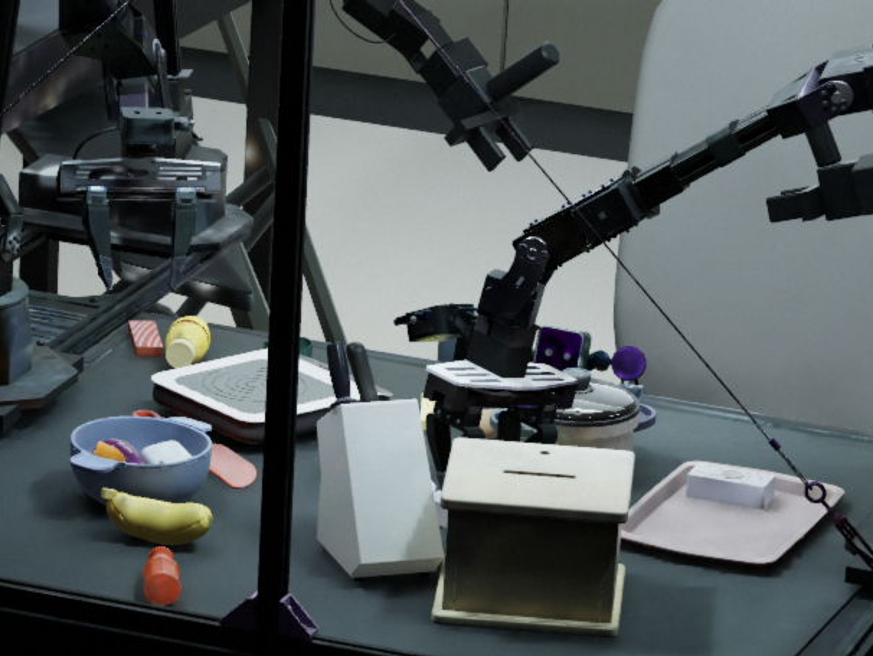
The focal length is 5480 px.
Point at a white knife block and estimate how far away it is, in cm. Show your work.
Pixel: (391, 522)
Edge pixels: (368, 402), (382, 575)
Size in the image = √((382 − 368)² + (575 − 402)²) = 174 px
Real size ≈ 14.4 cm
Distance from the camera = focal length × real size ÷ size in the image = 5480 × 14.4 ÷ 174 = 453.5 cm
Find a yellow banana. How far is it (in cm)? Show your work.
Pixel: (162, 525)
Edge pixels: (106, 511), (209, 529)
Size in the image = √((209 − 106)² + (529 − 511)²) = 105 px
Real size ≈ 8.9 cm
Distance from the camera = focal length × real size ÷ size in the image = 5480 × 8.9 ÷ 105 = 464.5 cm
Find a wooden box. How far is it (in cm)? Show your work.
Pixel: (500, 537)
Edge pixels: (446, 530), (619, 544)
Size in the image = √((619 − 446)² + (544 − 530)²) = 174 px
Real size ≈ 13.9 cm
Distance from the camera = focal length × real size ÷ size in the image = 5480 × 13.9 ÷ 174 = 437.8 cm
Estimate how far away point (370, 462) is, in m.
4.532
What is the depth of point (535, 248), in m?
4.574
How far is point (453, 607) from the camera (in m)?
4.457
